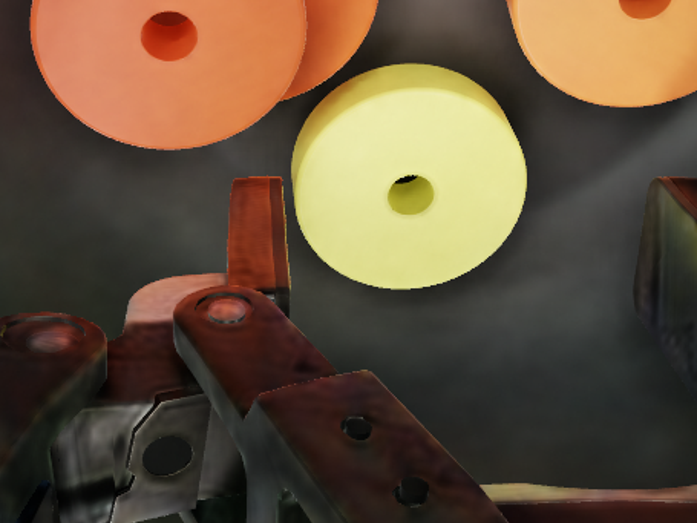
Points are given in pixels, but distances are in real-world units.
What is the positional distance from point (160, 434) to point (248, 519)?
16mm

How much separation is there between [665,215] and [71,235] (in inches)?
3.44

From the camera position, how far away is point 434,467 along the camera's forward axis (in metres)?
0.093

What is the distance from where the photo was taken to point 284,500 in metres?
0.099

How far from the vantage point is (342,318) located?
7.83 inches

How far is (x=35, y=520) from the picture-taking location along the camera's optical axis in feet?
0.332

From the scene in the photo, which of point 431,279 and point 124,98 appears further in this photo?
point 431,279

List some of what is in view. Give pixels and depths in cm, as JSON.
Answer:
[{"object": "yellow disc", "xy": [426, 115], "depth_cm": 17.1}]

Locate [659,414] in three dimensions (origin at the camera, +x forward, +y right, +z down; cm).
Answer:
(19.2, 4.9, 2.4)

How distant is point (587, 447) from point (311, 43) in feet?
0.267

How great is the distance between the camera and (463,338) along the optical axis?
7.92 inches

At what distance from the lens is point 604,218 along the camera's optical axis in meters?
0.196

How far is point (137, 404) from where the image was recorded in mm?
116

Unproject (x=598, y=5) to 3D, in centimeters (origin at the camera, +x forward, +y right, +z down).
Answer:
(16.2, 3.4, -3.6)

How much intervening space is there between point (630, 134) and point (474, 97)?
0.032 meters

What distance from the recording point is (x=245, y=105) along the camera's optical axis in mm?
154

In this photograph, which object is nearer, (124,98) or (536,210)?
(124,98)
